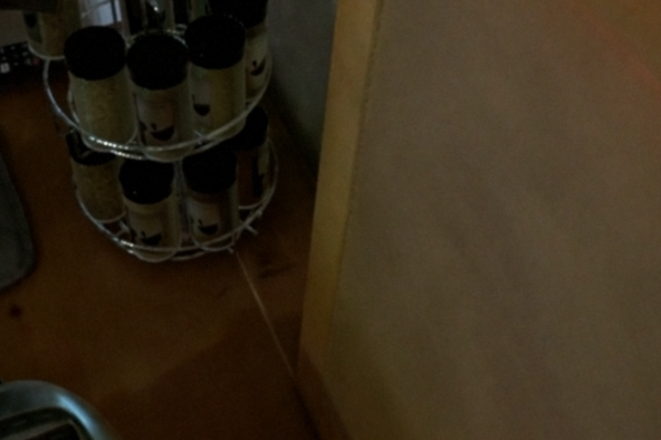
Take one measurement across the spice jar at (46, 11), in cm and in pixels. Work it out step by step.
Actual span ≈ 4.2 cm
Edge pixels: (22, 15), (80, 7)
Span in the image = √((80 − 22)² + (15 − 7)²) = 59 px
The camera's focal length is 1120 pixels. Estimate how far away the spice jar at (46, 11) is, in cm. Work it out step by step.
Distance from the camera = focal length × actual span ÷ span in the image = 1120 × 4.2 ÷ 59 = 79.7 cm
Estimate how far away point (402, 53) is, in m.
0.529
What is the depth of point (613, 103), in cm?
37.7
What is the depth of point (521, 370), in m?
0.494
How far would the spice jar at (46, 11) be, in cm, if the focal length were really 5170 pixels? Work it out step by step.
Distance from the camera = focal length × actual span ÷ span in the image = 5170 × 4.2 ÷ 59 = 368.0 cm
